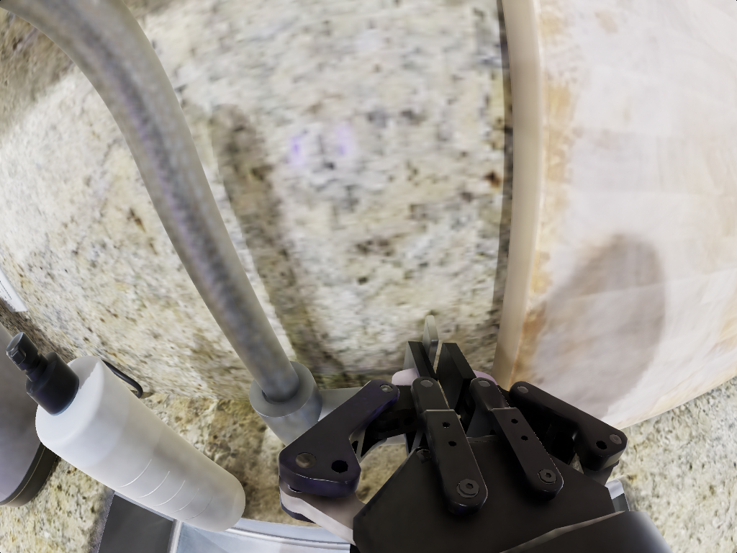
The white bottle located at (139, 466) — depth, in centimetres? I'd say 11.8 cm.
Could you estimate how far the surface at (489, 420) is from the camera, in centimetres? It's 10.2 cm away.
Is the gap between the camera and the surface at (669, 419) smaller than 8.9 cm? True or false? false
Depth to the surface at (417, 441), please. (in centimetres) About 10.2 cm from the camera.
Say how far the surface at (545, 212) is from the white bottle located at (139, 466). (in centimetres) About 23.2 cm.
